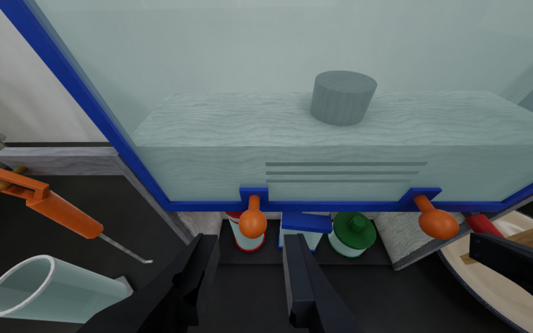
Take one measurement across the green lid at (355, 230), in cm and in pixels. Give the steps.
Actual size ≈ 6.9 cm
Endpoints: (334, 230), (375, 230)
Size in pixels = 375 − 334 = 41 px
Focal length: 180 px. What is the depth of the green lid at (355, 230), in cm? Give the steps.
Depth = focal length × actual size / size in pixels = 180 × 6.9 / 41 = 30.3 cm
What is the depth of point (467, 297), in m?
0.277
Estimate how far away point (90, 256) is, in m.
0.327
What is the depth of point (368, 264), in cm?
30.8
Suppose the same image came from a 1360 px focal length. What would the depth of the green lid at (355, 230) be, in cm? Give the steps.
Depth = focal length × actual size / size in pixels = 1360 × 6.9 / 41 = 228.9 cm
